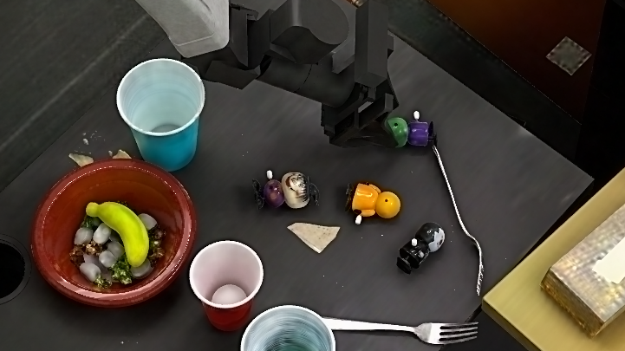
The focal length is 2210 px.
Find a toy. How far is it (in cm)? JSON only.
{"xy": [295, 188], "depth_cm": 243.8}
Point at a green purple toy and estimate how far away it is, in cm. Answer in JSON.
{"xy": [421, 138], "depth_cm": 248.6}
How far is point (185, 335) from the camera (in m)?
2.388
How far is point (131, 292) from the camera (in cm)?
235.7
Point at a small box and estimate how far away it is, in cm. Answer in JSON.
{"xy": [608, 282], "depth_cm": 234.4}
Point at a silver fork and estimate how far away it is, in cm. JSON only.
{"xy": [432, 334], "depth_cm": 238.7}
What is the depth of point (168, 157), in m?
2.447
